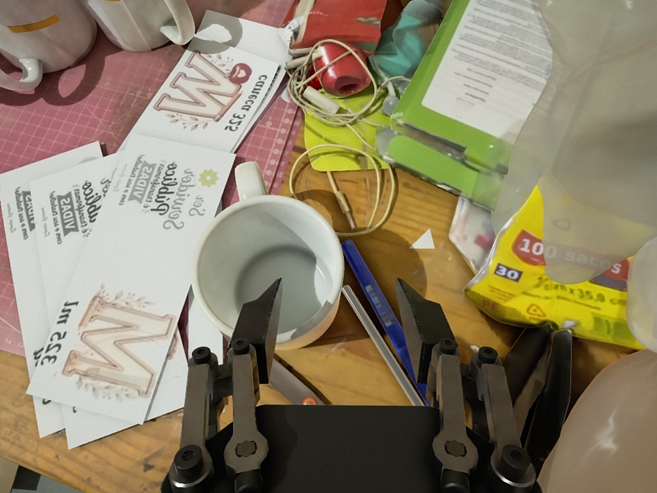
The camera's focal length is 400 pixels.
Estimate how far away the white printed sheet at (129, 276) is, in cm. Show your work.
Actual span: about 21.1 cm
Endpoints: (84, 409), (176, 142)
Apparent span = sqrt((176 - 84)^2 + (409 - 142)^2) = 282 px
Depth = focal length * actual span / apparent span = 400 * 21.1 / 282 = 29.9 cm
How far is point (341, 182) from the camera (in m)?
0.336
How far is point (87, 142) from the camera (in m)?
0.343
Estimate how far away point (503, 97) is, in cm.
29.6
